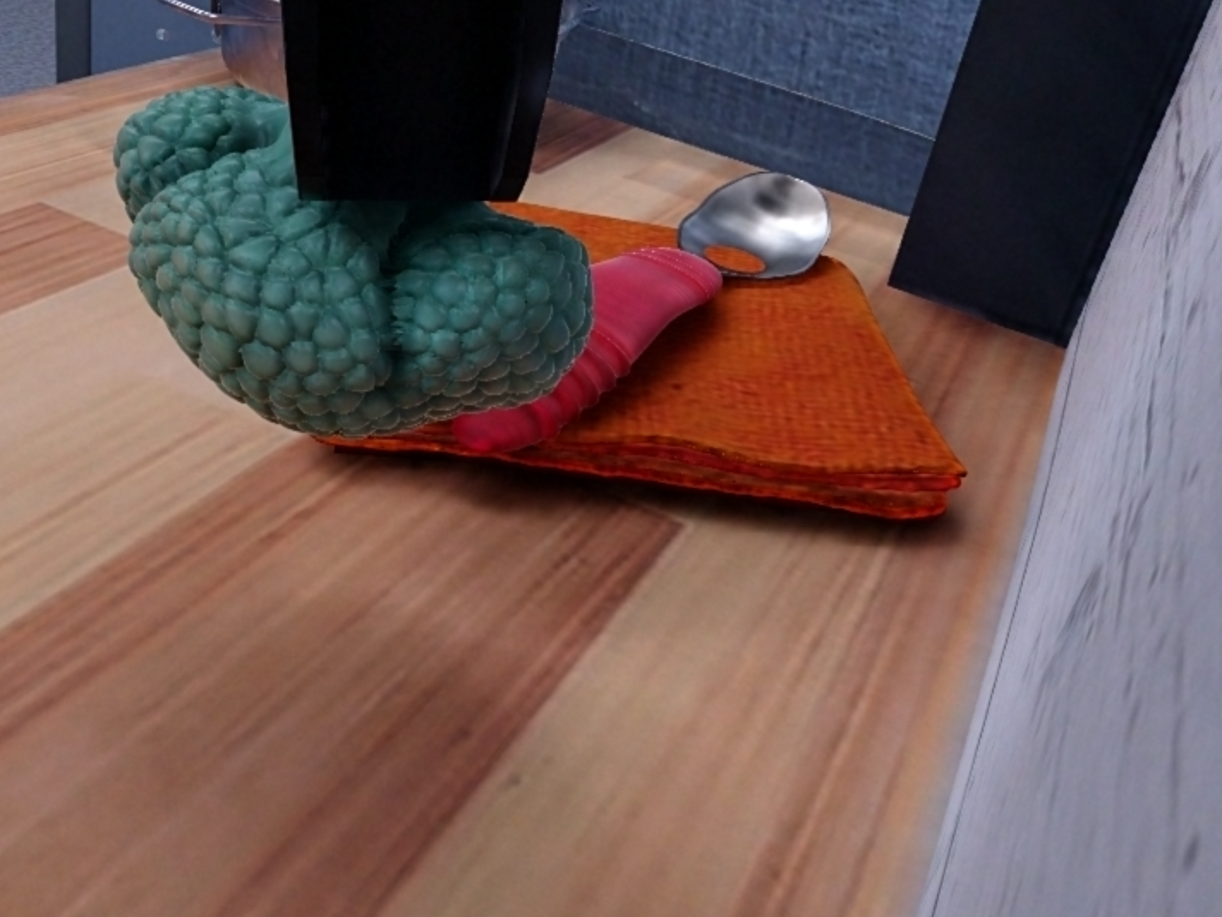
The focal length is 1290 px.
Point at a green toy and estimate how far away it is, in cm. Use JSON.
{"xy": [443, 344], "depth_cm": 13.2}
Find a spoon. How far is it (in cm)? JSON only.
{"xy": [780, 222], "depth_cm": 29.9}
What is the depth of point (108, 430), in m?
0.199
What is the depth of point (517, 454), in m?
0.207
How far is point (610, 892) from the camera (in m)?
0.142
